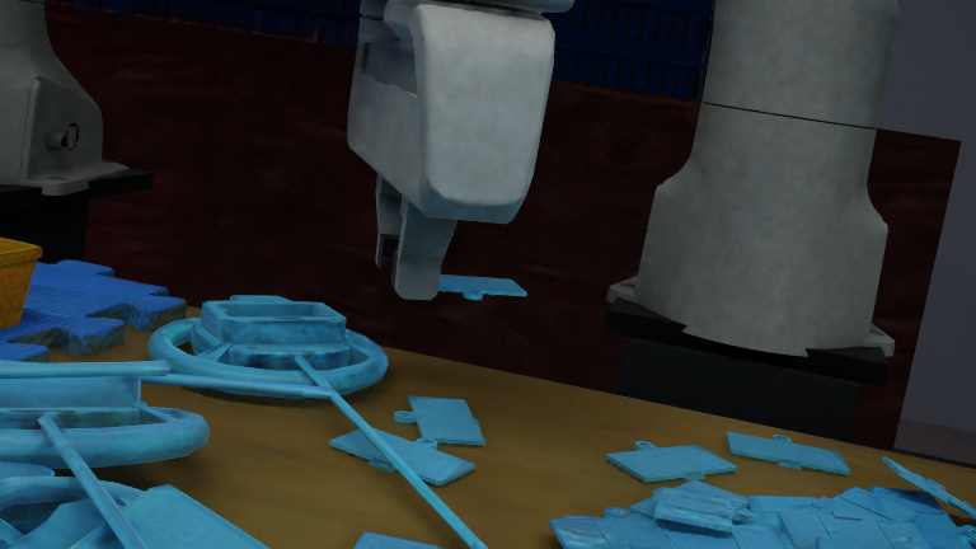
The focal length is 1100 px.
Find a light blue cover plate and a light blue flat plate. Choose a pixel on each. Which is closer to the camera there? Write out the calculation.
Light blue cover plate: pixel (788, 450), depth ~ 49.6 cm
Light blue flat plate: pixel (939, 493), depth ~ 42.5 cm
Depths: 42.5 < 49.6
Answer: light blue flat plate
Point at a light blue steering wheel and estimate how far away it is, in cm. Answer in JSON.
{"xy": [313, 328], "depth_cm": 49.8}
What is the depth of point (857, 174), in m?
0.668
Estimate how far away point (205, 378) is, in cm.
37.8
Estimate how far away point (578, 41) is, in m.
2.164
